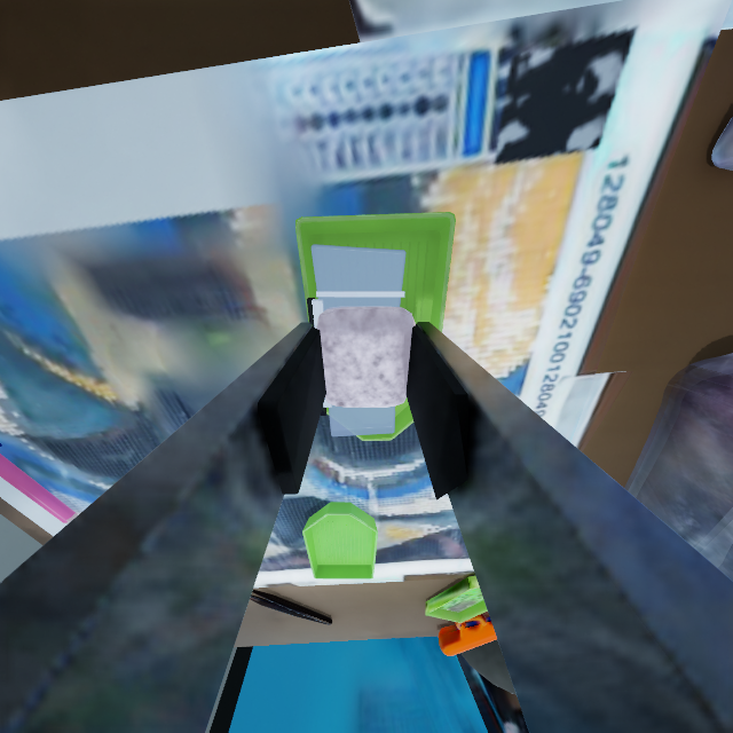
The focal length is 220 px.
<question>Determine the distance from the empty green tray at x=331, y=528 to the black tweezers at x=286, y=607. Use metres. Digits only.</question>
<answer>0.146</answer>
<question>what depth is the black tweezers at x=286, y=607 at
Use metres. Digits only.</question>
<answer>0.215</answer>
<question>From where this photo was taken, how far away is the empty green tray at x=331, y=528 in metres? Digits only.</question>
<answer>0.155</answer>
